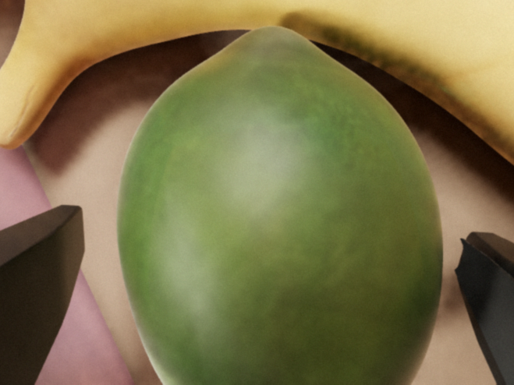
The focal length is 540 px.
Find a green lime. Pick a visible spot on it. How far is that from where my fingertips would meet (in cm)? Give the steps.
Where the fingertips would meet: pixel (270, 246), depth ≈ 10.9 cm
Green lime: pixel (267, 270), depth ≈ 7.3 cm
Ahead = object depth - fingertip depth = 7.3 - 10.9 = -3.6 cm
Right of the fingertips ≈ -0.3 cm
Down from the fingertips ≈ -0.3 cm
Total distance = sqrt(ahead^2 + right^2 + down^2) = sqrt((-3.6)^2 + (-0.3)^2 + (-0.3)^2) = 3.6 cm
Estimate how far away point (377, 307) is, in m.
0.077
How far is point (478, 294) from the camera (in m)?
0.097
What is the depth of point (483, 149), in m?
0.121
